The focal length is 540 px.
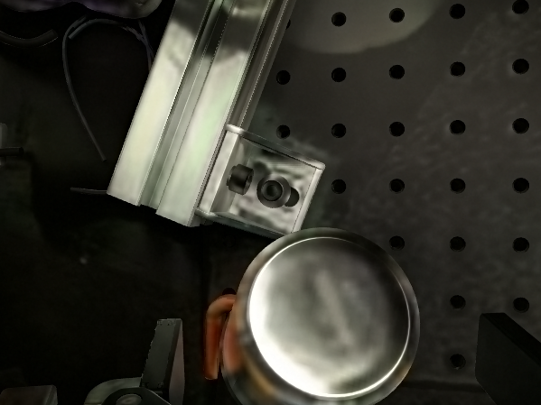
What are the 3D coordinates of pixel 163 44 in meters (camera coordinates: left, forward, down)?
(0.044, 0.218, -0.065)

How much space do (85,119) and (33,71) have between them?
0.043 metres

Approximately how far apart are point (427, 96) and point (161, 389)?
0.585 ft

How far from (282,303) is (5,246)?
20.0 centimetres

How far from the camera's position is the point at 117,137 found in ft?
0.903

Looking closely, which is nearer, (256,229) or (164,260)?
(256,229)

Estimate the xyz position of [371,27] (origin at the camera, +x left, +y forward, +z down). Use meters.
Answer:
(-0.045, 0.244, -0.079)

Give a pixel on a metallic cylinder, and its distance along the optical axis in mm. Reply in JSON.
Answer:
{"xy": [315, 292], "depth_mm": 150}

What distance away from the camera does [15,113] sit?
0.284 meters

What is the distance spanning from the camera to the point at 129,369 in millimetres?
273

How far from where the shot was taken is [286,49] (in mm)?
250

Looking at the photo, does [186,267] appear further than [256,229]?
Yes

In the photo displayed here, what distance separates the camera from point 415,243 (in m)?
0.241

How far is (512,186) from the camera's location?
0.235 meters

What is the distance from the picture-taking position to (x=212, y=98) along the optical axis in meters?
0.214

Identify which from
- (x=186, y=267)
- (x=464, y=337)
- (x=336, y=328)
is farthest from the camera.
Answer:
(x=186, y=267)

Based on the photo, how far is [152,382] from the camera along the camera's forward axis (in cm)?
11.8
